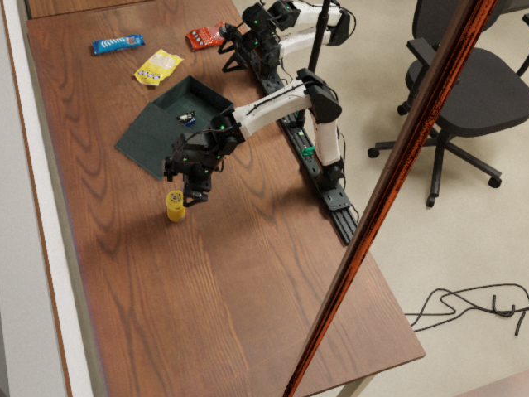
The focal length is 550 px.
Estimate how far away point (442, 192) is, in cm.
265.7
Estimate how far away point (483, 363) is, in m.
2.17
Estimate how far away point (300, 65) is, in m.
3.14
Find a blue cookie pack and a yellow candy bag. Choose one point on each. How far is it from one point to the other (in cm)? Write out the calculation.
Blue cookie pack: at (100, 46), depth ~ 198.5 cm
Yellow candy bag: at (156, 62), depth ~ 196.0 cm
Offset in the image plane ~ 21.1 cm
Depth offset = 198.5 - 196.0 = 2.5 cm
Straight-line distance = sqrt(offset in the image plane**2 + depth offset**2) = sqrt(21.1**2 + 2.5**2) = 21.2 cm
